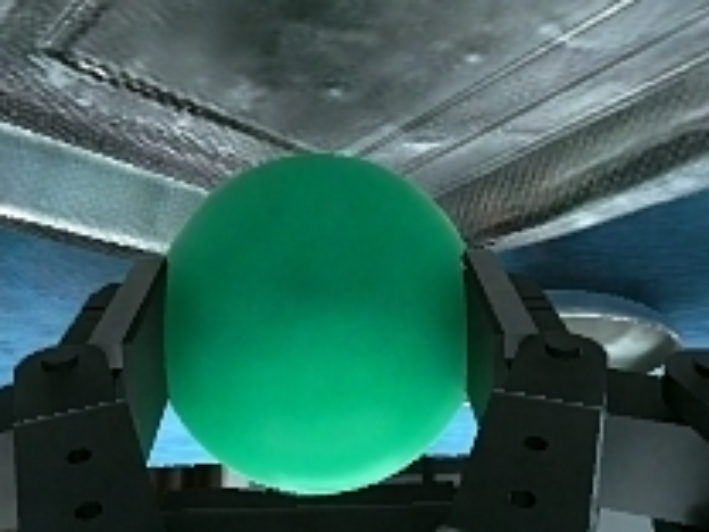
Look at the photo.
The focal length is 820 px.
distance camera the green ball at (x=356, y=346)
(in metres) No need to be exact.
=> Roughly 0.13 meters from the viewpoint.
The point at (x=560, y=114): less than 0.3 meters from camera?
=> Yep.
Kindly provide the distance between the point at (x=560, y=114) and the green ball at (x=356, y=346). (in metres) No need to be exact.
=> roughly 0.10 meters
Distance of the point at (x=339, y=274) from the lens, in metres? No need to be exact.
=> It's about 0.13 meters away.
